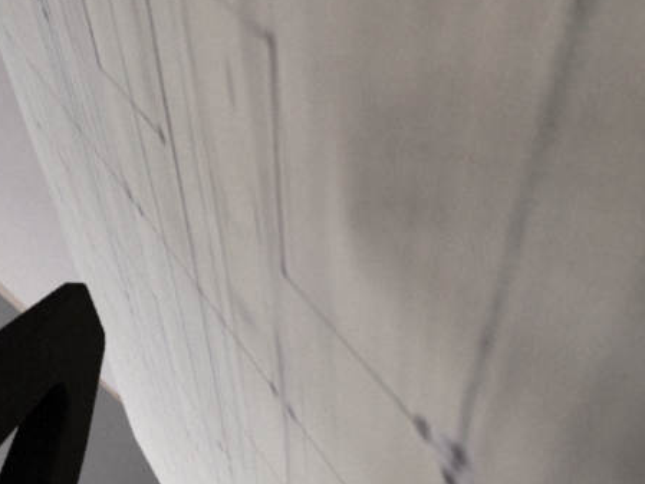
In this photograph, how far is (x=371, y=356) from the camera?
0.103 meters

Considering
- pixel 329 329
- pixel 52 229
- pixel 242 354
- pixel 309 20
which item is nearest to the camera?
pixel 309 20

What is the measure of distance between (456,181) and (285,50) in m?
0.033

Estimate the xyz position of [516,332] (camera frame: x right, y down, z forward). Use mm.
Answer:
(20, 10, 69)

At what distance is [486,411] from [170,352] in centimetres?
19.6

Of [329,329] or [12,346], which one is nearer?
[12,346]

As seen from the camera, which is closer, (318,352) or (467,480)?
(467,480)

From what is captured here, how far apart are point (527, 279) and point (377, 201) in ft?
0.080

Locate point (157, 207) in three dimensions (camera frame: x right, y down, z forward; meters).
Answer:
(-0.045, -0.010, 0.183)

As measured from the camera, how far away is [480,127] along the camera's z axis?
2.40 inches

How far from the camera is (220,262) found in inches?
5.99

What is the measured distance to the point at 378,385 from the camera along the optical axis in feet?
0.343

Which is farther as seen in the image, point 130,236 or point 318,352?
point 130,236

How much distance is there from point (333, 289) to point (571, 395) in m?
0.046

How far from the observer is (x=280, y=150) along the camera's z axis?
0.101 m

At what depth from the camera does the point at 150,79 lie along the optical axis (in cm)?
14.3

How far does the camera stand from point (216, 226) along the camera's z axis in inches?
5.67

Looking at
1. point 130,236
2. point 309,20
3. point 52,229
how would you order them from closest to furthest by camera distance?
point 309,20 < point 130,236 < point 52,229

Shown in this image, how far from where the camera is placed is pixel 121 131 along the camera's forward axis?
0.183 meters

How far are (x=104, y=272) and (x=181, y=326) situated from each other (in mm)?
124

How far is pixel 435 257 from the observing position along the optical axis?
0.250 feet

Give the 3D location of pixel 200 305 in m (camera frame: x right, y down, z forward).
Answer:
(-0.034, 0.017, 0.186)

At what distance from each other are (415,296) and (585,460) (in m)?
0.027
